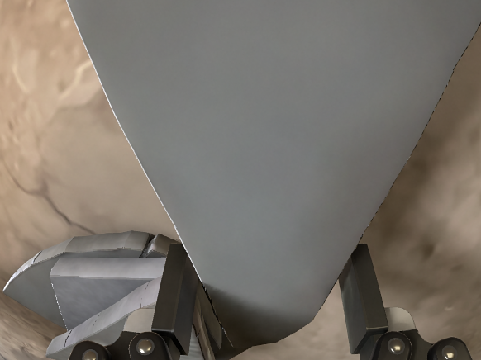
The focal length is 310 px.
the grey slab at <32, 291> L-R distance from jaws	left: 22.8 centimeters
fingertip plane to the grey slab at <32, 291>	3.5 centimeters
